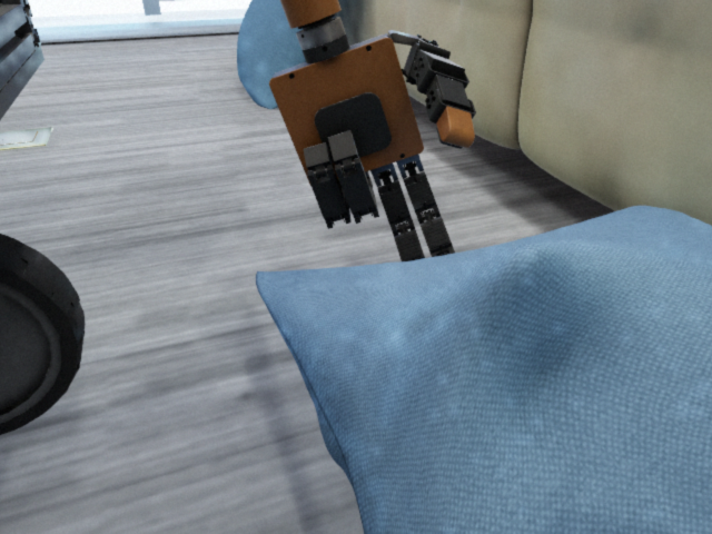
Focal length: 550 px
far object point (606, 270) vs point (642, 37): point (642, 37)
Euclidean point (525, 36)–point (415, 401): 0.666 meters
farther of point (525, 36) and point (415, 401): point (525, 36)
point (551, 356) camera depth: 0.244 meters
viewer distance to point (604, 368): 0.243 meters
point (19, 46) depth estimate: 0.357 meters
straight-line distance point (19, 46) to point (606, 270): 0.374 meters
